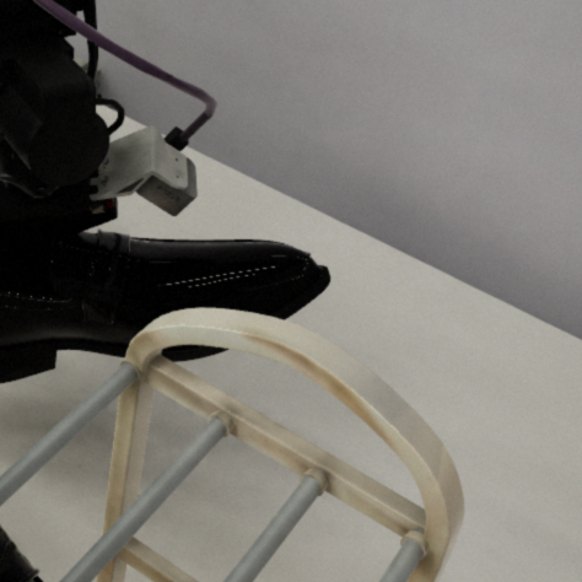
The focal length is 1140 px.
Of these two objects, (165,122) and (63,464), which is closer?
(63,464)

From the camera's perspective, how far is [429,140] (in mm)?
1201

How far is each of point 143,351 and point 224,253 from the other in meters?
0.298

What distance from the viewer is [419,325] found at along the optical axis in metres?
1.146

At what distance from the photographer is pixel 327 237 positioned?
1218mm

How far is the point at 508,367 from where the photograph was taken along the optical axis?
3.697 ft

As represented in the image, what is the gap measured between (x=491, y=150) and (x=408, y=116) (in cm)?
9.5

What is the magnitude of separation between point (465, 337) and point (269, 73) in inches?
14.31

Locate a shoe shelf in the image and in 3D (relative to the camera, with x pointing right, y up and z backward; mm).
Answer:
[289,344], at (-1, -23, -497)

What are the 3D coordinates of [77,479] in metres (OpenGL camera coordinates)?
(-0.176, -0.156, -0.939)

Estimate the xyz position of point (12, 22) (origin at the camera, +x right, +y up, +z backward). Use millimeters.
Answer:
(-180, 174, -729)

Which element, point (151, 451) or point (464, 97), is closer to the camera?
point (151, 451)

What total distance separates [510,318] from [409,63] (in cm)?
28.1

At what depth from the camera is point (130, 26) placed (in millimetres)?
1308

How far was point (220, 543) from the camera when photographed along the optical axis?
92.1cm

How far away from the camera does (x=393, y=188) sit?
49.54 inches

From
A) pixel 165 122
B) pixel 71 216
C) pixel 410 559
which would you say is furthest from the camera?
pixel 165 122

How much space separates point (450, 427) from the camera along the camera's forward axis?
1.056 m
